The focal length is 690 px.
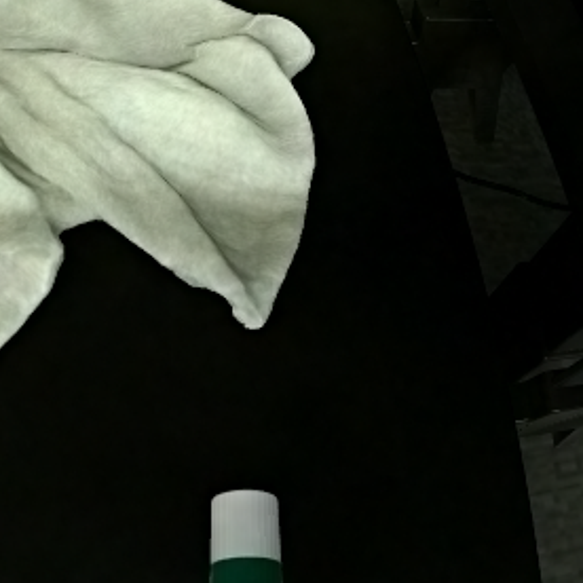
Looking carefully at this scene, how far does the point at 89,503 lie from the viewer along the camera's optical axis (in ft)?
0.84

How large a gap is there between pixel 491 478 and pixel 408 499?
38 millimetres

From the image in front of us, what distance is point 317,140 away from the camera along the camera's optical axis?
1.109 feet

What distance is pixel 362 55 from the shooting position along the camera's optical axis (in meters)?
0.37

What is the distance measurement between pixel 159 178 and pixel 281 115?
0.07m

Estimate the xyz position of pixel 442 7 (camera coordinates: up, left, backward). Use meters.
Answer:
(0.162, -0.089, -0.364)

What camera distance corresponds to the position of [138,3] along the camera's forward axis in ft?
1.12

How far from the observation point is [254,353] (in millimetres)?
289

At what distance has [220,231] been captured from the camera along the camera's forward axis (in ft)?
0.98

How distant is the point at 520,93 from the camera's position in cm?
134.4

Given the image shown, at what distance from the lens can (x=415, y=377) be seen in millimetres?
292

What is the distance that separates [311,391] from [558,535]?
88.4cm

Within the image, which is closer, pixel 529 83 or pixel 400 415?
pixel 400 415

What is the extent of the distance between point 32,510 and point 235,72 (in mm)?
223

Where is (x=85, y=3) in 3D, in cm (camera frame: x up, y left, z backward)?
(15.7, 10.8, -33.6)
